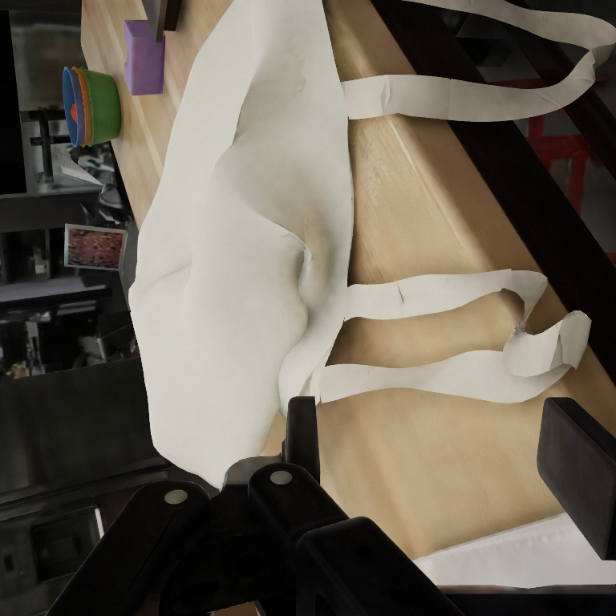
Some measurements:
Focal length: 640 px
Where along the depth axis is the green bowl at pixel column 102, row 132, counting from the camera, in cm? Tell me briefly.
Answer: About 99.1 centimeters.
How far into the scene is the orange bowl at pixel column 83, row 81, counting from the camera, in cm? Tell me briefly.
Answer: About 95.7 centimeters.
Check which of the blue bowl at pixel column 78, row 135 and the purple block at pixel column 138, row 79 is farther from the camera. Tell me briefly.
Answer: The blue bowl.
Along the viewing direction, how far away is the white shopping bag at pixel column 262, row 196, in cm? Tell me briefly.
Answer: Estimated at 41.7 centimeters.
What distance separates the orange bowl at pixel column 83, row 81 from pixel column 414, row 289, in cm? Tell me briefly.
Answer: I get 79.0 centimeters.
